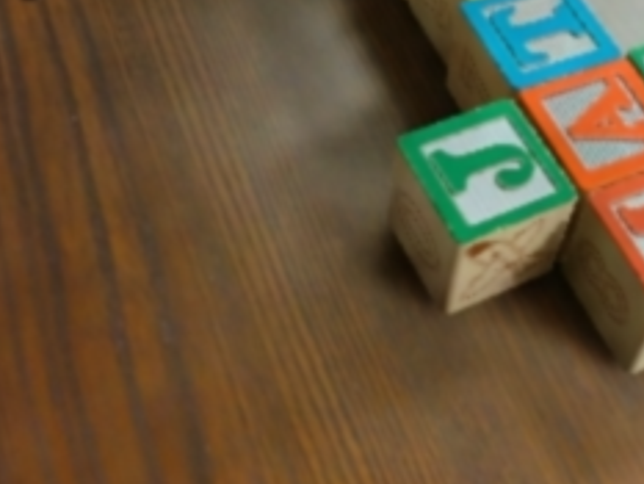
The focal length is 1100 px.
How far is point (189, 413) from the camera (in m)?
0.225
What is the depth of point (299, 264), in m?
0.250
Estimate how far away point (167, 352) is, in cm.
23.3
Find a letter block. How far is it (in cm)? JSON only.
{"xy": [485, 62], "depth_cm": 26.0}
